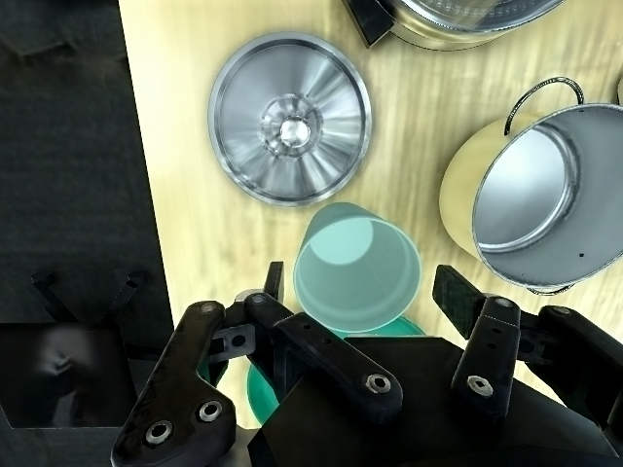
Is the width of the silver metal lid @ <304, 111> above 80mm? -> yes
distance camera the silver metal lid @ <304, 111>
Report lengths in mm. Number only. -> 199
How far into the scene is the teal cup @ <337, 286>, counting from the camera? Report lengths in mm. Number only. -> 216
